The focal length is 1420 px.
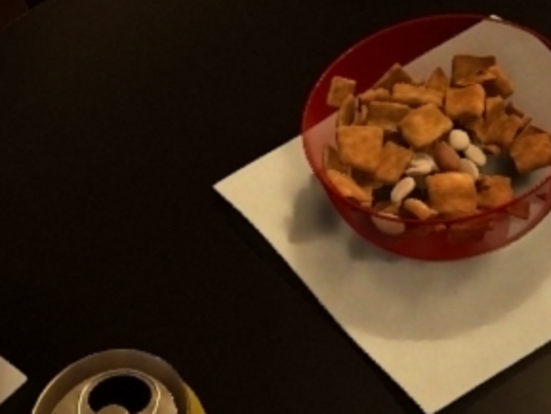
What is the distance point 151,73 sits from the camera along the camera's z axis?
73.3 cm

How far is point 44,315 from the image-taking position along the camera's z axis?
2.120 ft

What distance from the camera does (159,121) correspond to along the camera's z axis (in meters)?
0.710

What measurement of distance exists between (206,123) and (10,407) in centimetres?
17.6

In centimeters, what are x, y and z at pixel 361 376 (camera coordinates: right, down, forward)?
(3.6, 7.1, 59.3)

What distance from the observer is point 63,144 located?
714mm

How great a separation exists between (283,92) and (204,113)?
1.58 inches

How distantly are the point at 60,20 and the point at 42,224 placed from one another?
14.4 centimetres

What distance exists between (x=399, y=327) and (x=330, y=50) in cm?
17.5

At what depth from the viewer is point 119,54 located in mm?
748

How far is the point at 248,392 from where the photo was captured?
599mm

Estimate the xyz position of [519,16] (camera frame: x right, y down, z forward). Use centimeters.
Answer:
(11.9, -9.3, 70.7)

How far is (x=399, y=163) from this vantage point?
2.037 feet

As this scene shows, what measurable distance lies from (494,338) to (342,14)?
21.8 cm

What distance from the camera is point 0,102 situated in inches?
29.24

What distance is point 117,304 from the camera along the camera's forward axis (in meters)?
0.642

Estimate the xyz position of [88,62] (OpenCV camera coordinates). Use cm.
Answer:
(-9.9, -7.7, 74.9)
